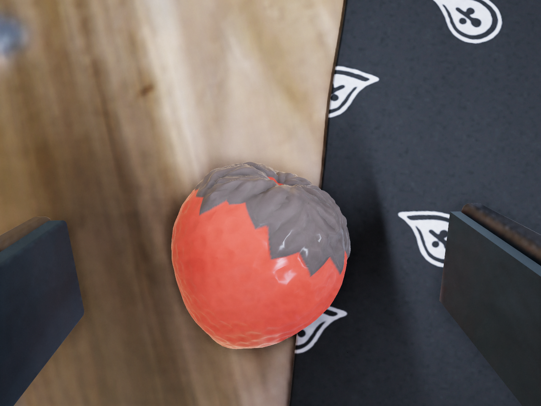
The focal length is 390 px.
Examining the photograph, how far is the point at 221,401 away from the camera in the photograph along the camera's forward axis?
0.110m

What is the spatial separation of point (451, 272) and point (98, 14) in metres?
0.118

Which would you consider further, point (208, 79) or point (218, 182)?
point (208, 79)

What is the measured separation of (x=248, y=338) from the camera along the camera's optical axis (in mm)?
81

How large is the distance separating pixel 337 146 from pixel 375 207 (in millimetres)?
21

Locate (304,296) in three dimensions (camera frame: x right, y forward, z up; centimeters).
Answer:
(0.6, 7.3, -1.8)

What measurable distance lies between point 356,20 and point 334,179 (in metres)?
0.047

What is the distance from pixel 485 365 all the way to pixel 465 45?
0.092 metres

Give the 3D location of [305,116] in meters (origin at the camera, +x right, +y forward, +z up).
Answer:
(0.010, 0.114, 0.026)

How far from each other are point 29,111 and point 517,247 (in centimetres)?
12.7

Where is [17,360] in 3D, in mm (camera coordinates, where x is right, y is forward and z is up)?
(-39, 60, -25)

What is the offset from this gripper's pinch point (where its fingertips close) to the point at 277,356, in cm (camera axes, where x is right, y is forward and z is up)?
(0.4, 3.1, -3.2)

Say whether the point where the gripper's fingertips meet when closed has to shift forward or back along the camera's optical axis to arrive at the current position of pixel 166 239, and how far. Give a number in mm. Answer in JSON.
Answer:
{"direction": "forward", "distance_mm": 33}

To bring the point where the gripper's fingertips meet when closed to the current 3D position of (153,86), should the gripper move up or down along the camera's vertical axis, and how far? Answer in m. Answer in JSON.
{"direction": "up", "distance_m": 0.047}

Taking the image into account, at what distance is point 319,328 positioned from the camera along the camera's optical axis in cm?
10.8

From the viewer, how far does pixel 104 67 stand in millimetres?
115

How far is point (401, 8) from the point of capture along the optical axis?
113 millimetres

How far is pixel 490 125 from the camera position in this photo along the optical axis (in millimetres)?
112

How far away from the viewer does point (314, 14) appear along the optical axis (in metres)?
0.115

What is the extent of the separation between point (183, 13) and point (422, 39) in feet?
0.233

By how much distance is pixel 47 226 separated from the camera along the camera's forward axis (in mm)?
72

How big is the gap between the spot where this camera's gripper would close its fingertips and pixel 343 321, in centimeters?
4.3

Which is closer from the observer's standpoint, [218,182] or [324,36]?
[218,182]

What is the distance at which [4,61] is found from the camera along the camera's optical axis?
11.5 centimetres

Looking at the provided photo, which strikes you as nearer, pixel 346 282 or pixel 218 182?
pixel 218 182
